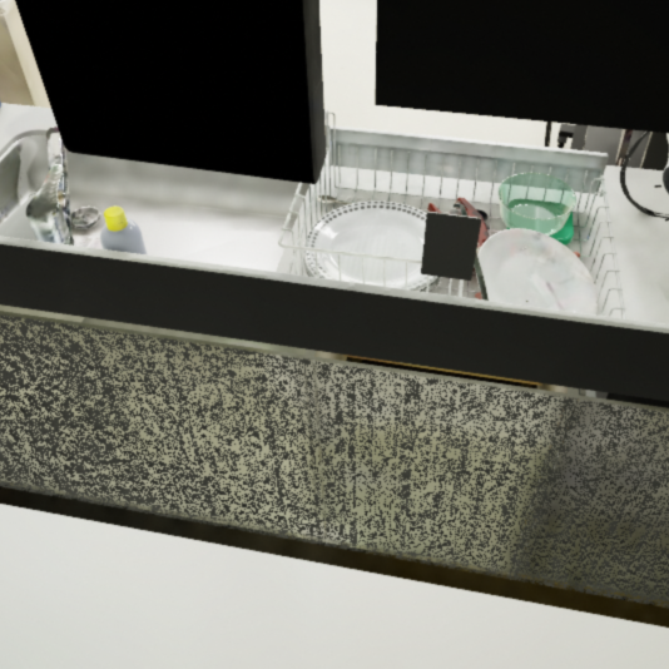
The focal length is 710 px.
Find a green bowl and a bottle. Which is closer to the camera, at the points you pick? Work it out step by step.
Green bowl: at (531, 212), depth ≈ 143.8 cm
Bottle: at (129, 236), depth ≈ 117.3 cm
Comparison: 117.3 < 143.8
Closer: bottle
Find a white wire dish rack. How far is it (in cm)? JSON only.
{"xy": [456, 155], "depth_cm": 146.2}
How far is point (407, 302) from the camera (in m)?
1.090
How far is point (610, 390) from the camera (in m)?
1.138
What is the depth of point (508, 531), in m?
1.535
